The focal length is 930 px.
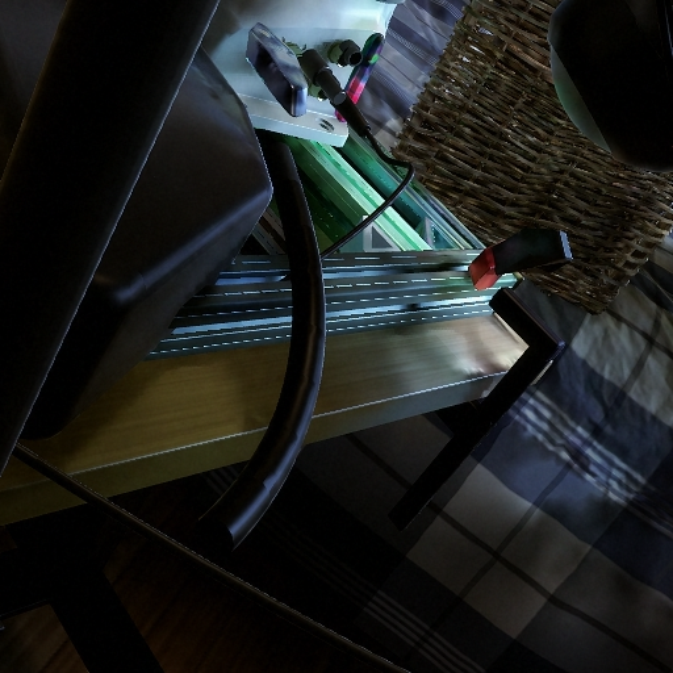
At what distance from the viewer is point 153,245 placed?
0.395 metres

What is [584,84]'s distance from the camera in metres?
0.456

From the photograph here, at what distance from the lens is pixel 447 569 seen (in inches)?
41.20

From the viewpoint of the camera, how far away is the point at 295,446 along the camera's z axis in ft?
1.348

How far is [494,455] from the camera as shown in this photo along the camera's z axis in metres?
0.994

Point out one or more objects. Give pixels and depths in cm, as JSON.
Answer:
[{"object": "black curved tube", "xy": [275, 460], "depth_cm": 39.6}]

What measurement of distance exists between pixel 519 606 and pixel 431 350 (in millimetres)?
512

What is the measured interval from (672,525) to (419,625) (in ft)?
1.019

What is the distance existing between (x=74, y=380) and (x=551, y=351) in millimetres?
369

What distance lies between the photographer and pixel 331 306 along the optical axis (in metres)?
0.571

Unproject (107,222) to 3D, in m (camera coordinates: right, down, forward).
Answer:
(-0.061, -0.030, 0.245)

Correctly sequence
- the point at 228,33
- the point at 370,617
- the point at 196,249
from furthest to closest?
the point at 370,617, the point at 228,33, the point at 196,249

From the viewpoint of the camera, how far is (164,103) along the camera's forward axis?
228mm

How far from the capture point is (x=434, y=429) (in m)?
0.993

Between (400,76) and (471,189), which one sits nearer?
(471,189)

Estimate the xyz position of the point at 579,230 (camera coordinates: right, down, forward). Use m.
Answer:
(0.256, -0.112, 0.978)

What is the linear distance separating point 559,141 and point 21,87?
2.105 ft

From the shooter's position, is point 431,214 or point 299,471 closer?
point 431,214
